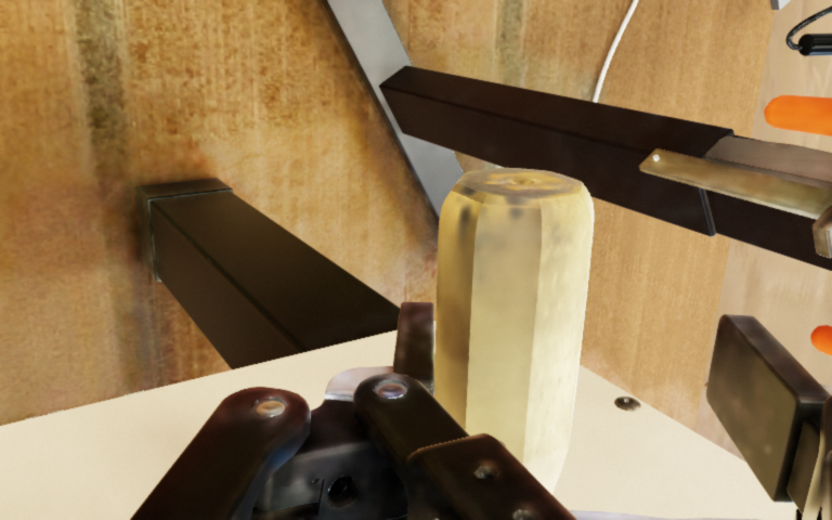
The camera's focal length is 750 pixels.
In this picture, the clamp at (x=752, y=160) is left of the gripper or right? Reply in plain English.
In this image, the clamp at (x=752, y=160) sits on the gripper's right.
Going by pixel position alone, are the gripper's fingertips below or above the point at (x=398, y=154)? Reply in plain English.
In the picture, the gripper's fingertips are below the point at (x=398, y=154).
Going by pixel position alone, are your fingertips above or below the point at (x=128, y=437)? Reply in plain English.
The fingertips appear above the point at (x=128, y=437) in the picture.
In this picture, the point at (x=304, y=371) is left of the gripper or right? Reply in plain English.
In this image, the point at (x=304, y=371) sits on the gripper's left.
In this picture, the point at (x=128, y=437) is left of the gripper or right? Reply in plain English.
In this image, the point at (x=128, y=437) sits on the gripper's left.
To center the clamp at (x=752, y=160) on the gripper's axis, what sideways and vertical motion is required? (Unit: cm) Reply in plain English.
In gripper coordinates, pointing the fingers straight at the clamp at (x=752, y=160) calls for a shift of 15.3 centimeters to the right and 1.7 centimeters down.
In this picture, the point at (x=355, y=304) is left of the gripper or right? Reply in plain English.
In this image, the point at (x=355, y=304) sits on the gripper's left.
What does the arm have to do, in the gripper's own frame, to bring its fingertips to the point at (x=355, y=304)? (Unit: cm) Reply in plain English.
In the tool frame, the offset from the fingertips to the point at (x=355, y=304) is 9.0 centimeters to the left, 16.3 centimeters down and 39.5 centimeters forward.
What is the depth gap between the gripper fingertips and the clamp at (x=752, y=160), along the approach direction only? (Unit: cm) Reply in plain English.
To be level with the clamp at (x=752, y=160), the gripper must still advance 27.1 centimeters.
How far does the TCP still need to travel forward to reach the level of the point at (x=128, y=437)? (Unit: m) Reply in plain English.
Moving straight along its axis, the tool tip reaches the level of the point at (x=128, y=437) after 0.161 meters.
